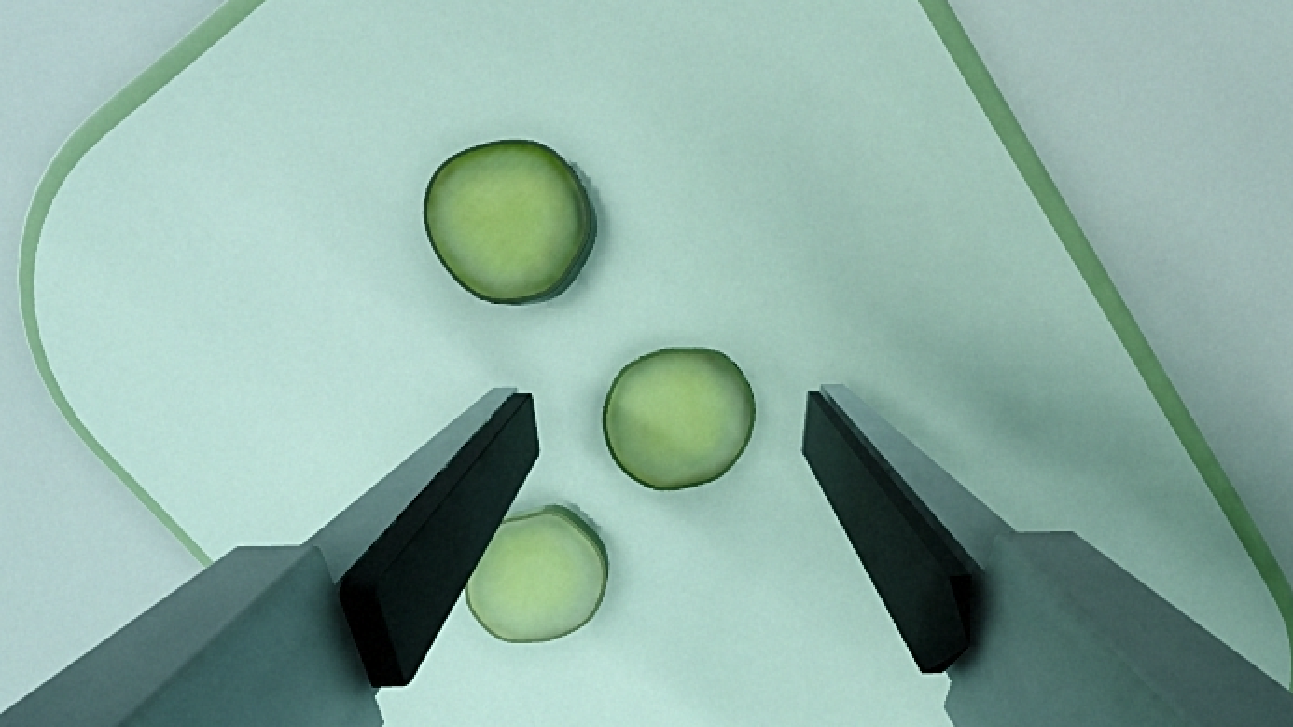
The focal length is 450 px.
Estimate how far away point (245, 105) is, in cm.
9.1
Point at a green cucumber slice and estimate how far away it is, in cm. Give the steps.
Location: (683, 392)
Edges: (603, 419), (755, 419)
Span in the image = 755 − 603 = 152 px
True span ≈ 3.3 cm
Depth = focal length × true span / span in the image = 450 × 3.3 / 152 = 9.8 cm
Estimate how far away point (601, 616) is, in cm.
10.6
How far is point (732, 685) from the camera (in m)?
0.11
